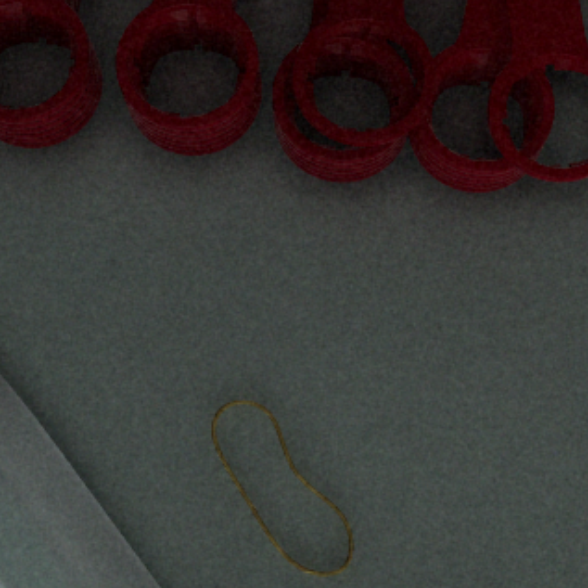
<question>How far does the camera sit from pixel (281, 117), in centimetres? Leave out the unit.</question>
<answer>34.1</answer>
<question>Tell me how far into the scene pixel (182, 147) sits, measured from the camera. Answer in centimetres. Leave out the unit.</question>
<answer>35.2</answer>
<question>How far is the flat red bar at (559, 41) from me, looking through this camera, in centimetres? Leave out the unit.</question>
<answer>34.3</answer>
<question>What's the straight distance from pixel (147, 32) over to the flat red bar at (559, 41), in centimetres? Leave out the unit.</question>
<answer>11.5</answer>
